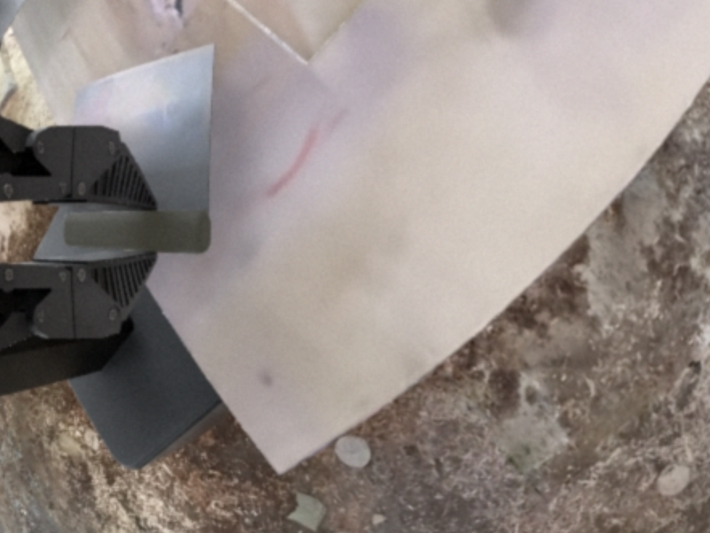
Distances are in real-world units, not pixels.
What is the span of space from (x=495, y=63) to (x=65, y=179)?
0.156 m

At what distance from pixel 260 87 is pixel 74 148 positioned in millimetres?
94

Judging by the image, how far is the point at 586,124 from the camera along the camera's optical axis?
0.470ft

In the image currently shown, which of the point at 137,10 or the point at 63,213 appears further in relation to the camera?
the point at 63,213

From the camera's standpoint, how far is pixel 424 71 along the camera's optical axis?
0.530 ft

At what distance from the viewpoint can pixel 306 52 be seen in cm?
19.1

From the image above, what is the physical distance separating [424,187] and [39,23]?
12.78 inches

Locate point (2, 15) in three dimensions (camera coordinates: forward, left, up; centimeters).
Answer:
(23.0, 27.3, 19.6)

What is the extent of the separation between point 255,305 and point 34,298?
102 mm

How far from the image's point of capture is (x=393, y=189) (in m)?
0.170

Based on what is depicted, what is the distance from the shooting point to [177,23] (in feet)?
0.656

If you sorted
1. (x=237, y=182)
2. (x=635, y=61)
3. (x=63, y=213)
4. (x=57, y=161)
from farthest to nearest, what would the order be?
(x=63, y=213)
(x=237, y=182)
(x=635, y=61)
(x=57, y=161)

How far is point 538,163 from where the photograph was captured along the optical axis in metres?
0.151

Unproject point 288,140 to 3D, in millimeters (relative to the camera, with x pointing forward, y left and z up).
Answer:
(183, 28, 53)

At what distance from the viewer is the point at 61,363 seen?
25.95 inches

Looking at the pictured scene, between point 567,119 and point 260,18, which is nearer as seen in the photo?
point 567,119

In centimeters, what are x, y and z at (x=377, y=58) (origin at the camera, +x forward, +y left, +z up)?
(16.7, -1.1, 8.3)

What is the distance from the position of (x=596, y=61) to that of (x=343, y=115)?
104 millimetres

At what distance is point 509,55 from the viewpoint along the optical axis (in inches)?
5.90

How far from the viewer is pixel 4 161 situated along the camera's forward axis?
0.293ft

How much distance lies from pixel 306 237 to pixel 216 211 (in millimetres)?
48

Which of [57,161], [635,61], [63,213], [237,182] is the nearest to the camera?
[57,161]

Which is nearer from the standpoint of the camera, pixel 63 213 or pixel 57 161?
pixel 57 161
